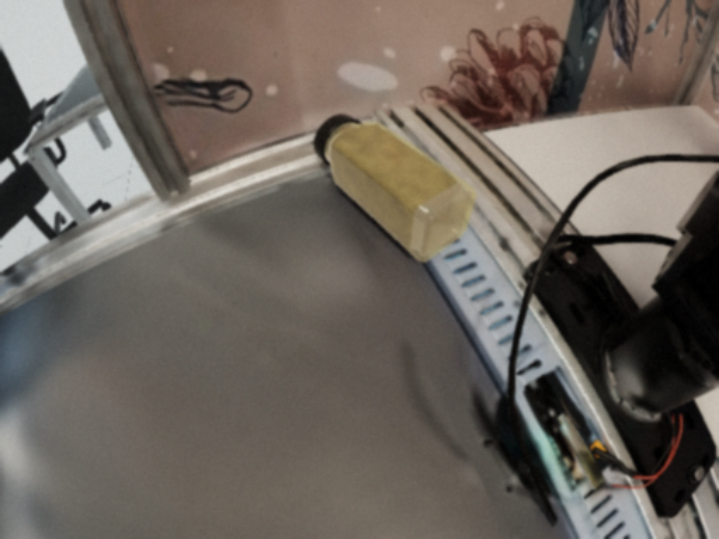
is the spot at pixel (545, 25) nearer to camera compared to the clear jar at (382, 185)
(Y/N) N
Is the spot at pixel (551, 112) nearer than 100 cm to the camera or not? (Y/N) Y
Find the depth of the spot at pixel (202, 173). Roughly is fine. Somewhere near 29 cm.
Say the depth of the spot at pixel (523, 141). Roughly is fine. 31 cm or so.
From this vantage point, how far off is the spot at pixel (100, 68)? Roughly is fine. 16 cm from the camera.
